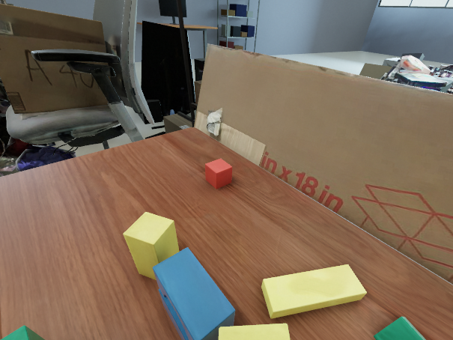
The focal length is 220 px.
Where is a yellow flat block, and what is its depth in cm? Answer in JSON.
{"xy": [284, 297], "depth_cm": 18.7}
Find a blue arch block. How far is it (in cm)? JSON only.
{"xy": [181, 291], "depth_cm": 14.3}
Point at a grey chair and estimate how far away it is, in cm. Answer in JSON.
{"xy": [119, 25], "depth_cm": 103.6}
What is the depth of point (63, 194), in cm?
29.3
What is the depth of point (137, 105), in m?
1.055
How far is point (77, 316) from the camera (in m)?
0.179
